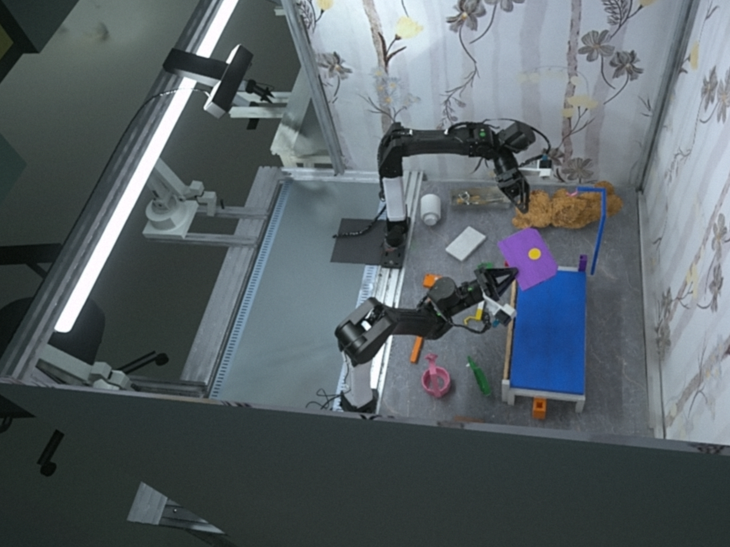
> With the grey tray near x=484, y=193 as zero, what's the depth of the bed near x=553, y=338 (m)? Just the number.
-0.44
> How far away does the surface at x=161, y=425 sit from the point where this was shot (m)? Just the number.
0.87
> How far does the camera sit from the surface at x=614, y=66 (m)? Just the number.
1.70
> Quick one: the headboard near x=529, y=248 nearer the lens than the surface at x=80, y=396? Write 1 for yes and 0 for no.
0
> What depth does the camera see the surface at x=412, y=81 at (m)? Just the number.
1.89
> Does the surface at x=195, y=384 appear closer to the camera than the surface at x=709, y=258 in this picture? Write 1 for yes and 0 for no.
0
